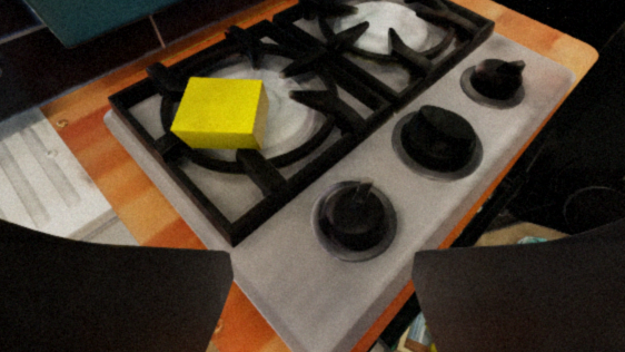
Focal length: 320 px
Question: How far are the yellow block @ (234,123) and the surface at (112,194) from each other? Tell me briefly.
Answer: Roughly 10.5 cm.

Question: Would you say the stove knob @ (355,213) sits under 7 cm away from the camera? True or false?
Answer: false

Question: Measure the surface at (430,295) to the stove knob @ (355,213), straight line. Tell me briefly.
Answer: Estimated: 7.9 cm.

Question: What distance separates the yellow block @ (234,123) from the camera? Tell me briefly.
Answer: Roughly 16.2 cm from the viewpoint.

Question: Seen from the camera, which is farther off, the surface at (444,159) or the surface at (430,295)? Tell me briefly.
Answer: The surface at (444,159).

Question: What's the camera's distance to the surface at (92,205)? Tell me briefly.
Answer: Around 20.4 cm.

